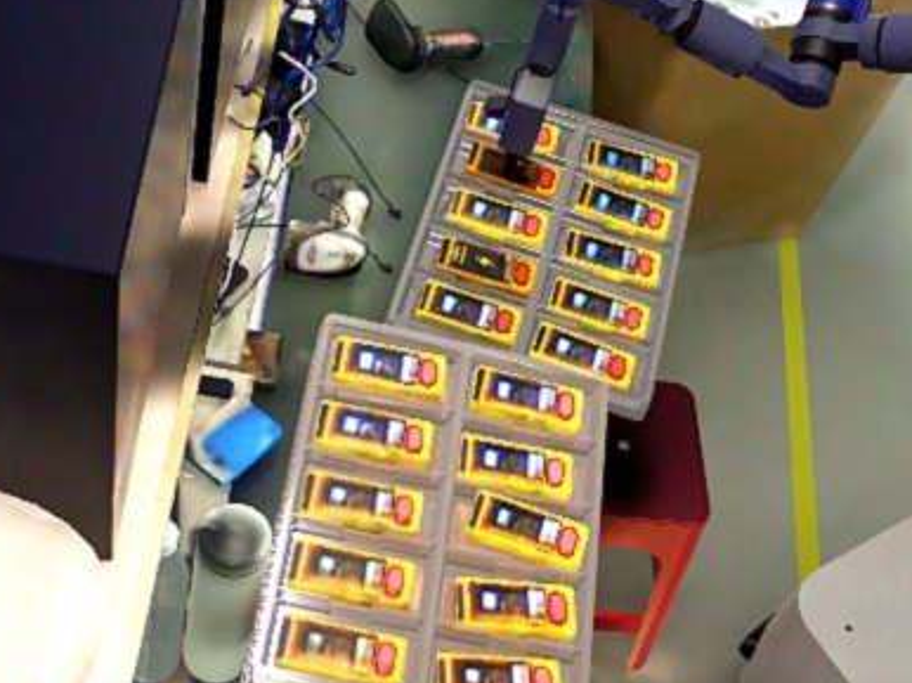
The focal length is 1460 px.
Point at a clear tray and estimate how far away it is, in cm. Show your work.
Location: (412, 280)
Edge pixels: (427, 202), (675, 284)
Apparent size = √((675 - 427)² + (284 - 202)²) = 261 px
Physical size ≈ 34.4 cm
Distance = focal length · physical size / apparent size = 1460 · 34.4 / 261 = 192.4 cm
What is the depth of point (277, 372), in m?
1.74
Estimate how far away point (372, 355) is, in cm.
167.6
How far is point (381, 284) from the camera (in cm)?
187.1
